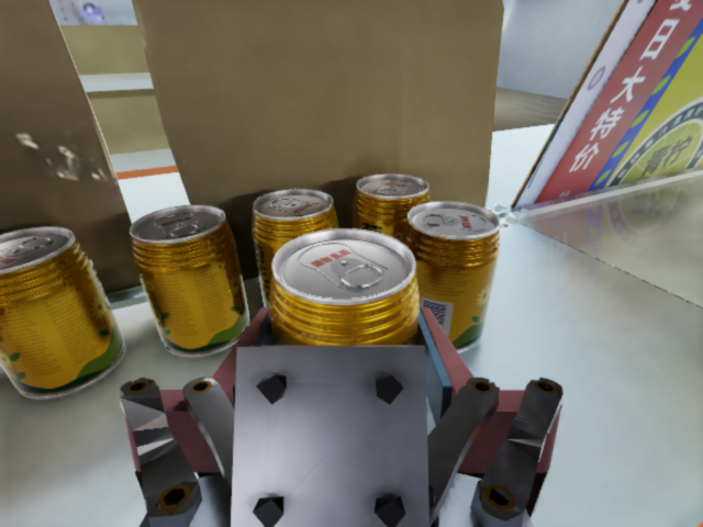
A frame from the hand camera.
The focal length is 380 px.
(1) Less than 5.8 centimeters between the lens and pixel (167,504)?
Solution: No.
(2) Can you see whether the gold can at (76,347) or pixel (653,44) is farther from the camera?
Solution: Pixel (653,44).
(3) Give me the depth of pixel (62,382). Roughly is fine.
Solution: About 23 centimeters.
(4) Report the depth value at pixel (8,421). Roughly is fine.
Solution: About 22 centimeters.
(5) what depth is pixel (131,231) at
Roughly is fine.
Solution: About 23 centimeters.
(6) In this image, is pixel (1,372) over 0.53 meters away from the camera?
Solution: No.
